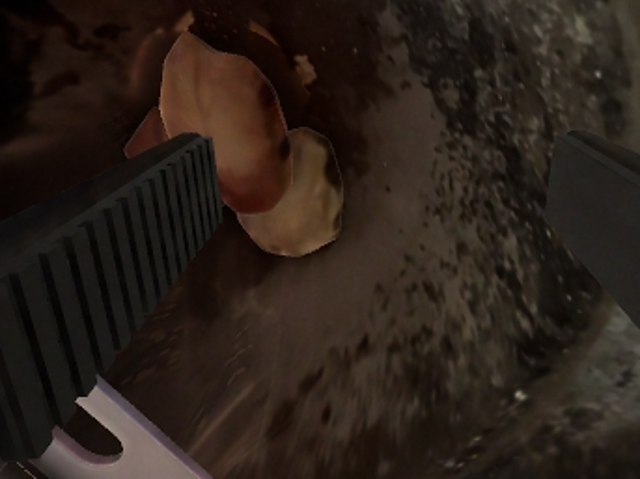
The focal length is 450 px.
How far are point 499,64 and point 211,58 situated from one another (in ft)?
0.632

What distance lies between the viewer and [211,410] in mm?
349

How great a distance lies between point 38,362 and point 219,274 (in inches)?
13.29

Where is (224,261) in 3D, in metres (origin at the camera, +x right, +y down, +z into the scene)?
(-0.072, 0.012, 0.392)

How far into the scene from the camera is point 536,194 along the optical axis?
0.213 meters

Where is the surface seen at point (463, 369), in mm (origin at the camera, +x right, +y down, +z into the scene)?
(85, 70, 261)

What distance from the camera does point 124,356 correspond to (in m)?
0.366

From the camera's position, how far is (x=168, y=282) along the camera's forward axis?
0.085 m

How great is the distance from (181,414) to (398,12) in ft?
1.005

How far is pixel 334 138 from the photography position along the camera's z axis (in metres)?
0.349

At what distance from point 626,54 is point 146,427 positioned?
267mm

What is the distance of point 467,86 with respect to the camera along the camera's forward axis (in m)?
0.233

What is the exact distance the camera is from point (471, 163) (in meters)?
0.255

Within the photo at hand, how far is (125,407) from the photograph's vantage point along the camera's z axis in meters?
0.245
